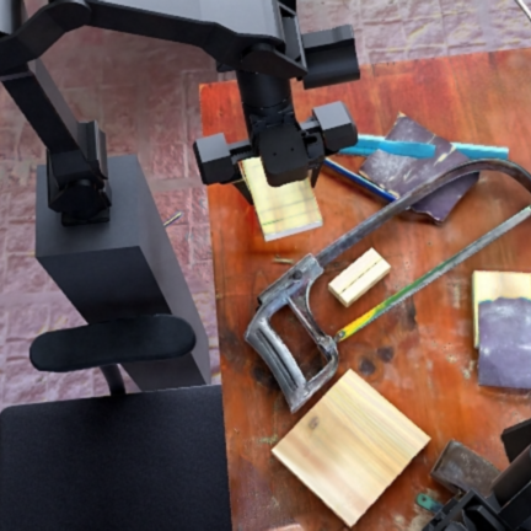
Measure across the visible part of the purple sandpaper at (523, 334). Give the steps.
Actual span ≈ 10.7 cm
Endpoints: (523, 298), (523, 388)
Apparent span = 388 - 298 = 90 px
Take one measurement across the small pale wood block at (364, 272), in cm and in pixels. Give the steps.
Actual span ≈ 7.7 cm
Endpoints: (335, 297), (382, 258)
Apparent span = √((382 - 335)² + (297 - 258)²) = 61 px
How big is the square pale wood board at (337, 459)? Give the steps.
Actual span ≈ 13.6 cm
Endpoints: (309, 490), (391, 404)
Apparent span = √((391 - 309)² + (490 - 404)²) = 119 px
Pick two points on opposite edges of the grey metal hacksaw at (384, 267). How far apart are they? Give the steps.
Actual span ≈ 41.2 cm
Endpoints: (265, 361), (517, 164)
Apparent span = √((517 - 265)² + (361 - 164)²) = 320 px
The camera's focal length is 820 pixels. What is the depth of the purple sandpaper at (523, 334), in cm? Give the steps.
Distance from the camera = focal length × actual span / apparent span = 820 × 10.7 / 90 = 97.5 cm
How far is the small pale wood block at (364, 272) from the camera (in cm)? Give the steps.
Distance from the camera = focal length × actual span / apparent span = 820 × 7.7 / 61 = 103.5 cm
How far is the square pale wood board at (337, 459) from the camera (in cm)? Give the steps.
Distance from the camera = focal length × actual span / apparent span = 820 × 13.6 / 119 = 93.7 cm
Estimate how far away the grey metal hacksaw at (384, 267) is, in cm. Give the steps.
Distance from the camera = focal length × actual span / apparent span = 820 × 41.2 / 320 = 105.6 cm
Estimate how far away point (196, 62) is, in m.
2.217
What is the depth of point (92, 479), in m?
1.346
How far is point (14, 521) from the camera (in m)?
1.330
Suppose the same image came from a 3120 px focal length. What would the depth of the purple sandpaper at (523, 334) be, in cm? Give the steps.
Distance from the camera = focal length × actual span / apparent span = 3120 × 10.7 / 90 = 370.9 cm
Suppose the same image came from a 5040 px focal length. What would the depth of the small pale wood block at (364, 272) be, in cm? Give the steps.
Distance from the camera = focal length × actual span / apparent span = 5040 × 7.7 / 61 = 636.2 cm
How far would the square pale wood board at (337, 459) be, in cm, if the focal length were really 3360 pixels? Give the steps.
Distance from the camera = focal length × actual span / apparent span = 3360 × 13.6 / 119 = 384.0 cm
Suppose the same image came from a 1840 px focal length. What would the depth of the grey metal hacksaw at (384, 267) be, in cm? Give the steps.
Distance from the camera = focal length × actual span / apparent span = 1840 × 41.2 / 320 = 236.9 cm
